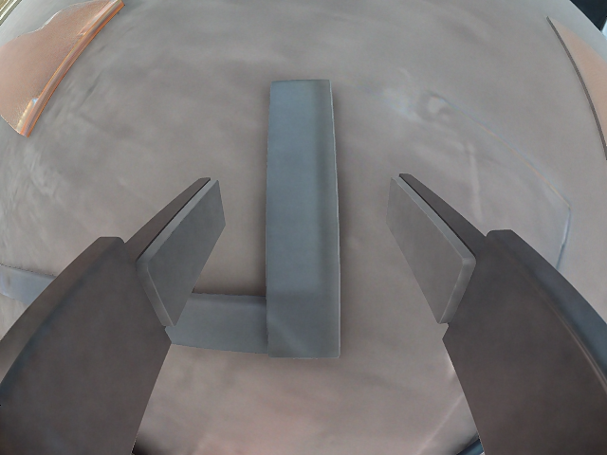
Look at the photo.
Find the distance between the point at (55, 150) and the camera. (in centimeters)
13.3
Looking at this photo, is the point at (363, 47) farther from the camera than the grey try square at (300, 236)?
yes
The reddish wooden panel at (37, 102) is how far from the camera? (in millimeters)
130
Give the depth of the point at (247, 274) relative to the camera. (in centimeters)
12.0
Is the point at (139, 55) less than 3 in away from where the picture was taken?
no
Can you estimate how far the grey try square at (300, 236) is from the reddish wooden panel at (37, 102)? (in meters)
0.272
